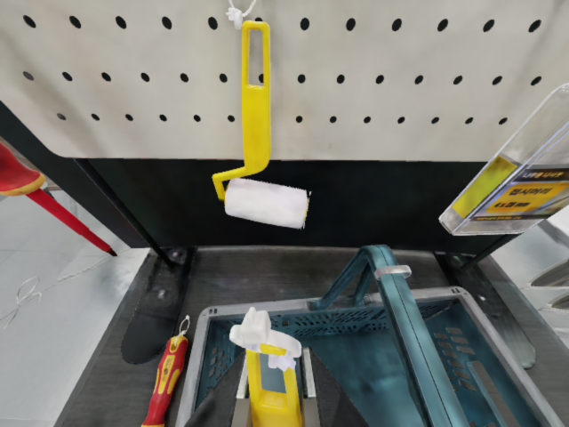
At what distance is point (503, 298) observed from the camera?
362mm

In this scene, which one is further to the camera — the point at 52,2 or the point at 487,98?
the point at 487,98

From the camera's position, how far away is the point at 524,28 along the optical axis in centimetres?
12.3

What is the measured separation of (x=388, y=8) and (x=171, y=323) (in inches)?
17.75

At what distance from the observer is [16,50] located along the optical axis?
5.24 inches

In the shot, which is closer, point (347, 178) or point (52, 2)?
point (52, 2)

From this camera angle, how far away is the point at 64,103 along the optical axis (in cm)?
15.8

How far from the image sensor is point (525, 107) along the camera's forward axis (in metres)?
0.157

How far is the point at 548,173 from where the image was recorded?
0.356 ft

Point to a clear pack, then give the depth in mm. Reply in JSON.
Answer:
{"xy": [502, 203], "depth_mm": 125}

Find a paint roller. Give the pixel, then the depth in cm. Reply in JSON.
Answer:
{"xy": [261, 205], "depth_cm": 18.3}

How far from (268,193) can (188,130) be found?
0.091 m

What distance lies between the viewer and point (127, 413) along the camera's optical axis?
0.258 m

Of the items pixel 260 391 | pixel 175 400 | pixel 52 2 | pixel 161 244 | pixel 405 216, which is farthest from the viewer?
pixel 161 244

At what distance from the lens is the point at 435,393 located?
83 millimetres

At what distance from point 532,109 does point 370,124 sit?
12.9 centimetres

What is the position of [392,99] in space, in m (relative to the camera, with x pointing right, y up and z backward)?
(0.085, 0.090, -0.153)

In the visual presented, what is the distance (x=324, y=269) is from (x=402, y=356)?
1.002 feet

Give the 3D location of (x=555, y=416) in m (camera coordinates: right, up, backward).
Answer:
(0.213, -0.160, -0.152)
